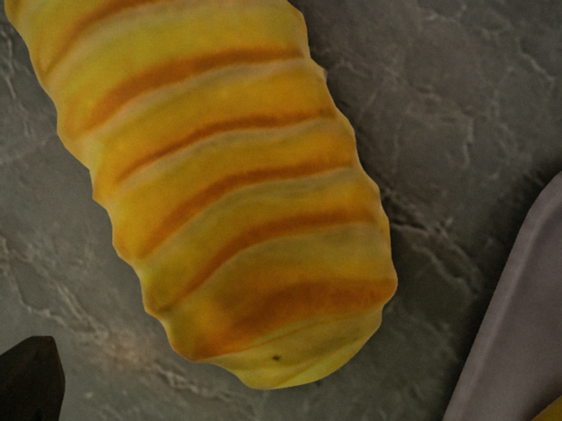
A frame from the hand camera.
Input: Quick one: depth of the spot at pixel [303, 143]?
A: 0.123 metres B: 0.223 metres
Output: A
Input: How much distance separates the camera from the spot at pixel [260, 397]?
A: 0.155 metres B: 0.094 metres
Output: A
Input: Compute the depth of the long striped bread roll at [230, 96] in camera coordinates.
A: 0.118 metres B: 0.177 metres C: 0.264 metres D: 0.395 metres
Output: A
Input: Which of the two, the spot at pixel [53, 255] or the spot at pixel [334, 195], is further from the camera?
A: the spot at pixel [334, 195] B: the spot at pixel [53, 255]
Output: B
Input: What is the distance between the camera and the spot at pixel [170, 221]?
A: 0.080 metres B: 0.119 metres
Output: B
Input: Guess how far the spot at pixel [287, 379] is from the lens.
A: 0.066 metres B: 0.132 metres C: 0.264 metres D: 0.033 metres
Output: B
